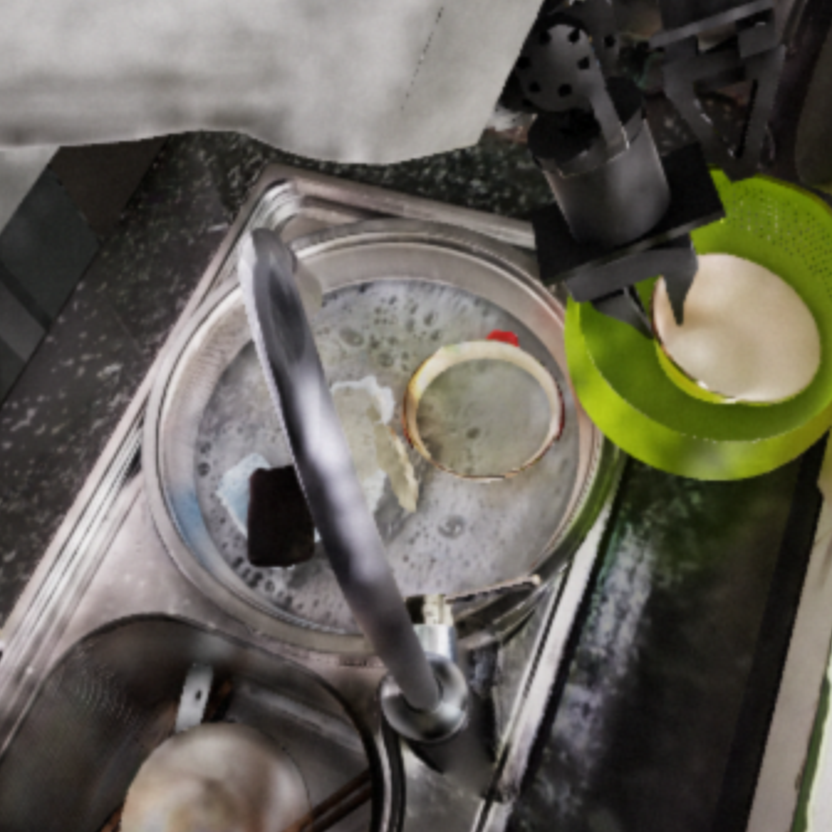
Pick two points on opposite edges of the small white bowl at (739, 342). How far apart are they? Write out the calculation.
Physical size ≈ 10.8 cm
Edges: (653, 329), (819, 329)
Apparent size = 819 − 653 = 166 px
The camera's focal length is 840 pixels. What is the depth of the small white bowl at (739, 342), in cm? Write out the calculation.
Depth = focal length × physical size ÷ apparent size = 840 × 10.8 ÷ 166 = 54.7 cm
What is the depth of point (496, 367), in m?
0.672
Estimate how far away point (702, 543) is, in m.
0.555
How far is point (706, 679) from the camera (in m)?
0.520
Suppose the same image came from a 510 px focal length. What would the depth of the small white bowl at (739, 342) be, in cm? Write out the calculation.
Depth = focal length × physical size ÷ apparent size = 510 × 10.8 ÷ 166 = 33.2 cm
